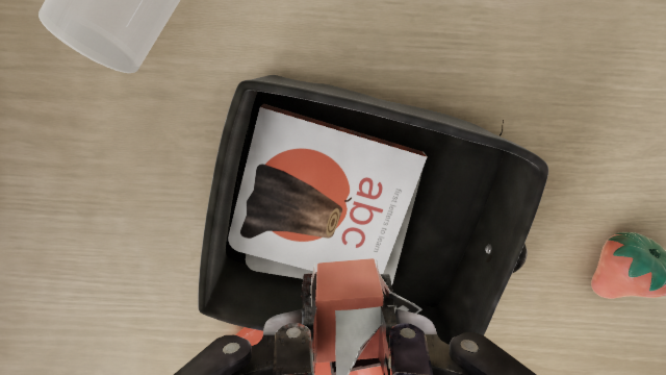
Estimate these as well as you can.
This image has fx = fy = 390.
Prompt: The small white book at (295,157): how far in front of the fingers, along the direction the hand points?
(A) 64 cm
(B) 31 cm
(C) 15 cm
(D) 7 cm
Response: (D)

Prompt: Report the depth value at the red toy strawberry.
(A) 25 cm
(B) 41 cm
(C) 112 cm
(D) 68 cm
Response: (A)

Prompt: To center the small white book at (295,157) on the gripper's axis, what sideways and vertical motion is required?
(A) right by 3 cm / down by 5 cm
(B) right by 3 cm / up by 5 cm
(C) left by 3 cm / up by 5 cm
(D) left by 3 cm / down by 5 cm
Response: (C)

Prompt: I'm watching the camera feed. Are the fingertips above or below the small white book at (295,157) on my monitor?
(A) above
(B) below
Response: (B)

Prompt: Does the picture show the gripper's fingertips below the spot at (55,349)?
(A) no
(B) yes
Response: (A)

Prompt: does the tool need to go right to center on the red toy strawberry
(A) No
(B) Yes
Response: (B)

